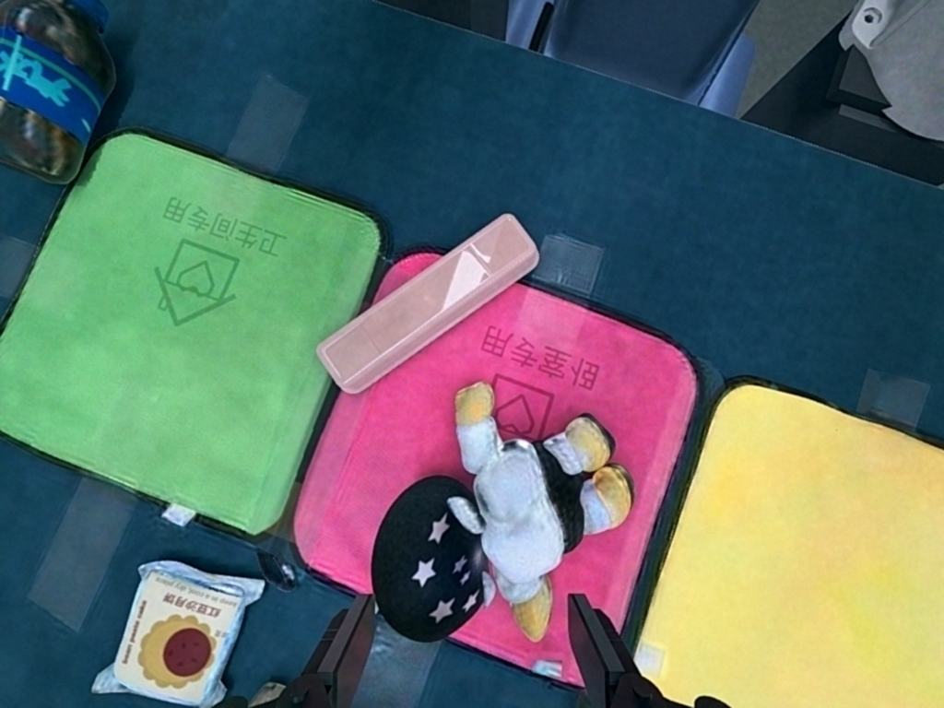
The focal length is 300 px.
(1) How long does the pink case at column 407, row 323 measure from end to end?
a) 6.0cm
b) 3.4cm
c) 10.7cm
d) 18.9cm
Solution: d
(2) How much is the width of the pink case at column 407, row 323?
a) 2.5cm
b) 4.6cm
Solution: b
